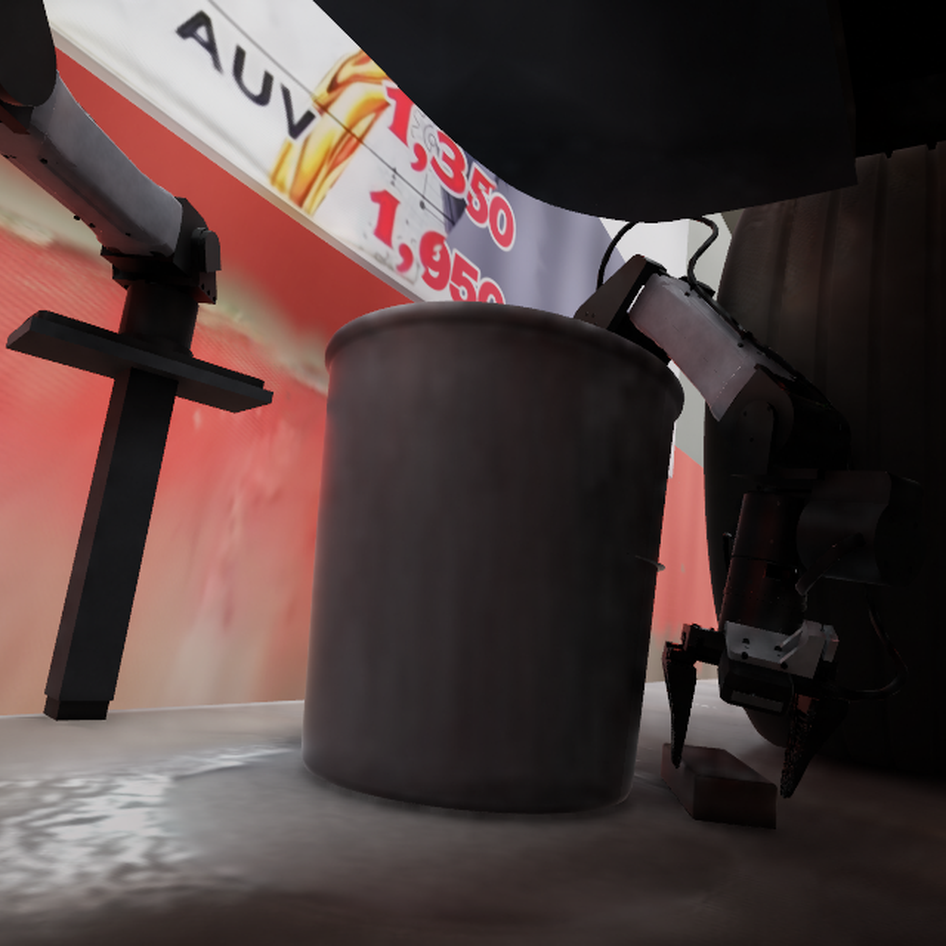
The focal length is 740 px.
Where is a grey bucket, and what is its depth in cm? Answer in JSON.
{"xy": [544, 655], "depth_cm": 46.2}
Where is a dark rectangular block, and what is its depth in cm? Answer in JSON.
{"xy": [710, 772], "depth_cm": 51.7}
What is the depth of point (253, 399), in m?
0.732
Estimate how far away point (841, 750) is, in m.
0.801
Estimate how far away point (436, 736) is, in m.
0.450
